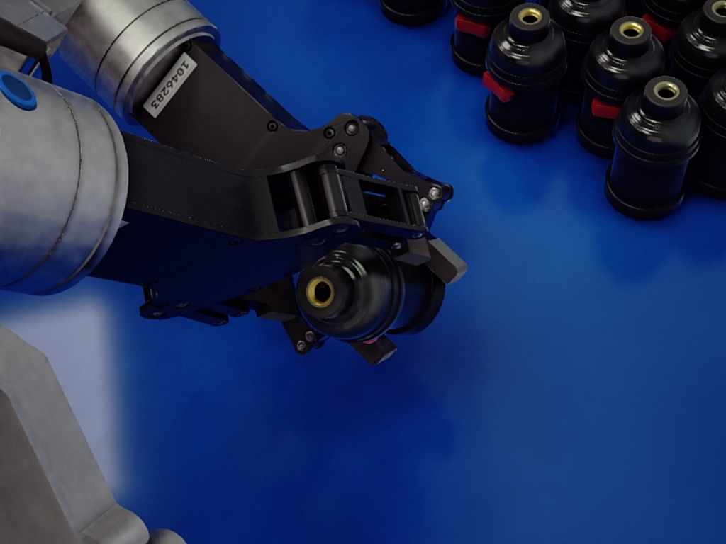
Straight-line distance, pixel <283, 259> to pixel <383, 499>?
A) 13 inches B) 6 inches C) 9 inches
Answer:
B
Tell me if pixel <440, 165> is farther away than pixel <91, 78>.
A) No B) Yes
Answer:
B
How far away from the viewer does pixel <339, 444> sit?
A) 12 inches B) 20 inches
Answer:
B
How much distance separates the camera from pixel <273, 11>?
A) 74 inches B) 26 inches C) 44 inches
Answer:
B
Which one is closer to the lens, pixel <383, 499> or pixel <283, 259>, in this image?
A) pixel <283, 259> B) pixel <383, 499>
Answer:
A
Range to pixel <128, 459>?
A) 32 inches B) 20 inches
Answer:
B
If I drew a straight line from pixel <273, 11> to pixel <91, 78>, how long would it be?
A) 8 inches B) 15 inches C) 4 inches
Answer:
A
